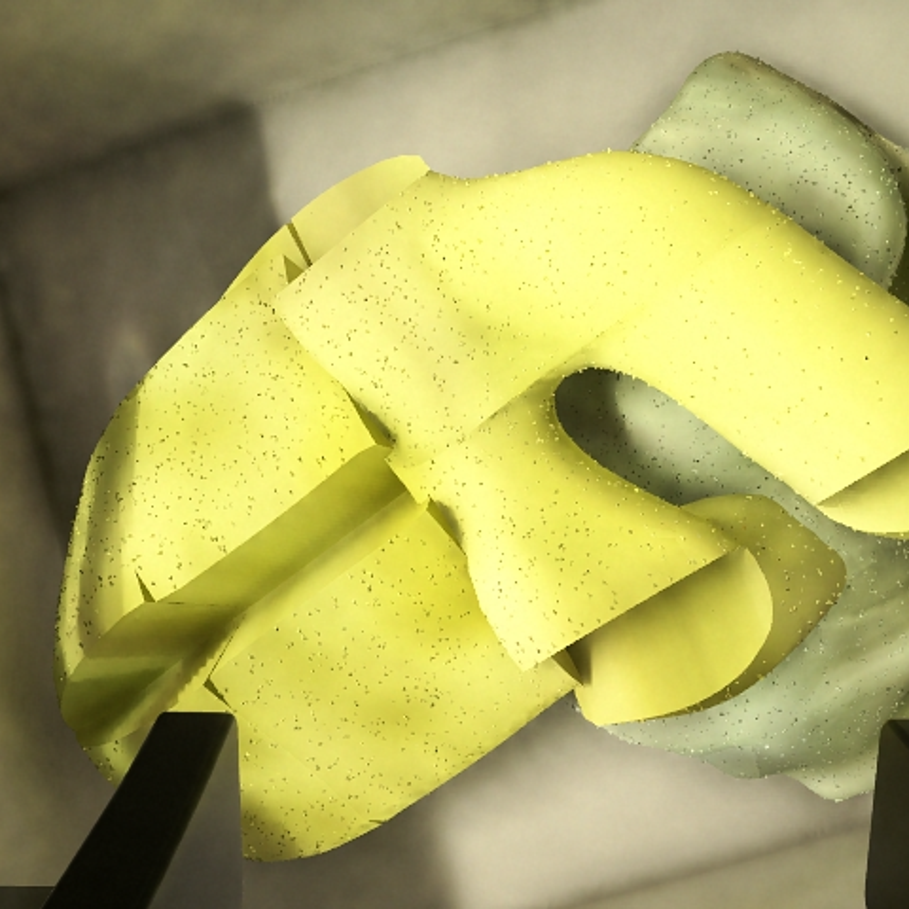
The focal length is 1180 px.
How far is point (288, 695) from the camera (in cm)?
28.4
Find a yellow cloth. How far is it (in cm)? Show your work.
Pixel: (305, 493)
Edges: (90, 760), (817, 238)
Span in pixels = √((817 − 90)² + (760 − 238)²) = 895 px
Physical span ≈ 21.7 cm
Distance from the camera = focal length × physical span ÷ span in pixels = 1180 × 21.7 ÷ 895 = 28.6 cm
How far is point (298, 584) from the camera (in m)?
0.300
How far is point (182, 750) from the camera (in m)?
0.101
